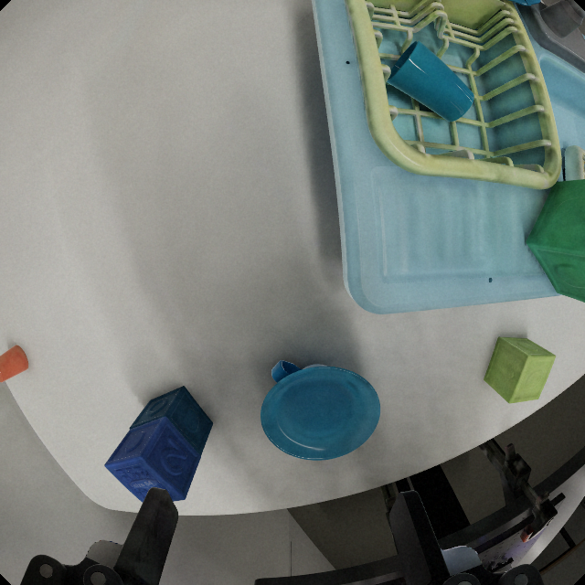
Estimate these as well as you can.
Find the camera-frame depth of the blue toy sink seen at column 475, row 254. 130 mm
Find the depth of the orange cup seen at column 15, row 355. 244 mm
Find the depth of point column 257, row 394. 262 mm
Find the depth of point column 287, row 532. 1151 mm
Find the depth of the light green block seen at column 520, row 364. 204 mm
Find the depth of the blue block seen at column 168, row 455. 184 mm
